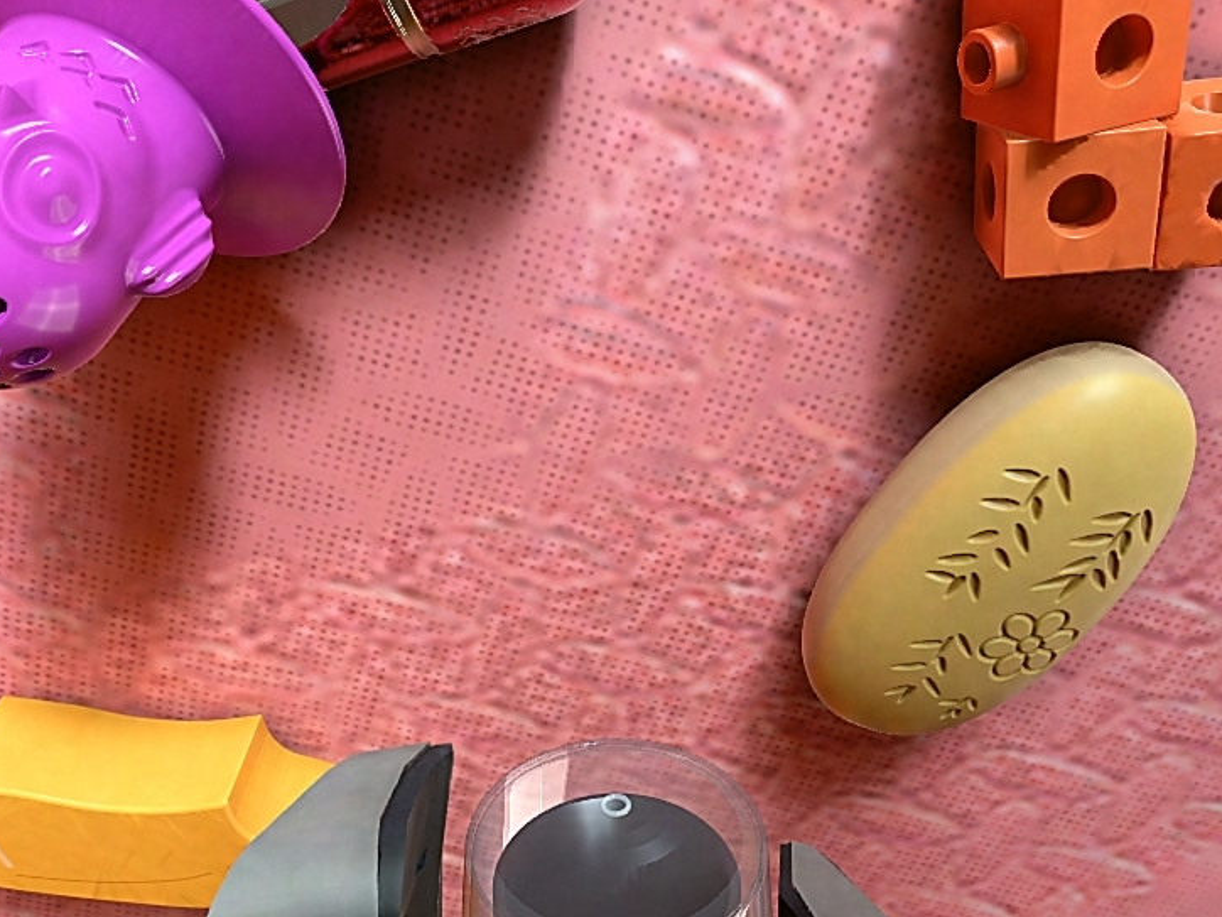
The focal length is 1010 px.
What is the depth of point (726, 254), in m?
0.159
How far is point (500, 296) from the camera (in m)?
0.163
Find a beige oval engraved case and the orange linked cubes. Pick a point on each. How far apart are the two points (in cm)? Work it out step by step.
Beige oval engraved case: at (1000, 487), depth ≈ 15.0 cm
Orange linked cubes: at (1119, 36), depth ≈ 13.1 cm
Offset in the image plane ≈ 6.2 cm
Depth offset = 15.0 - 13.1 = 1.9 cm
Total distance = sqrt(offset in the image plane^2 + depth offset^2) = sqrt(6.2^2 + 1.9^2) = 6.5 cm
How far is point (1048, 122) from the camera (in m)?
0.128
